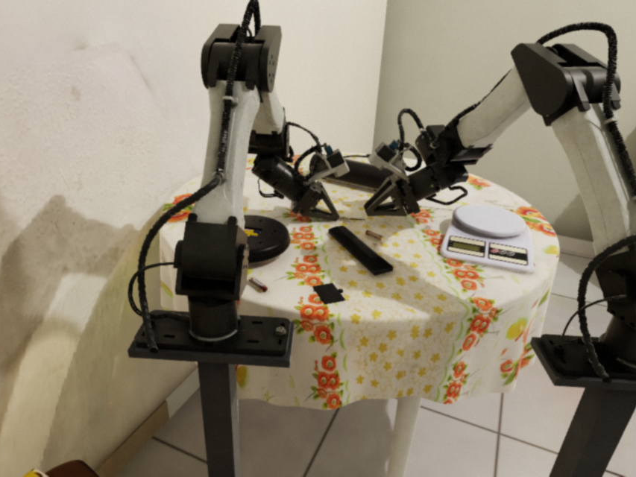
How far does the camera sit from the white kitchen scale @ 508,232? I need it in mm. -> I'd estimate 884 mm.
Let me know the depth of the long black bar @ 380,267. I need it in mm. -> It's about 789 mm away.
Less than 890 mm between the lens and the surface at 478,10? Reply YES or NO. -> NO
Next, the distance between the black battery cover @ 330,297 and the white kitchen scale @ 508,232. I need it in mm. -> I get 394 mm.
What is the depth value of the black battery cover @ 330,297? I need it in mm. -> About 720 mm from the camera.
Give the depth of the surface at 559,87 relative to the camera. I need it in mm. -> About 606 mm from the camera.
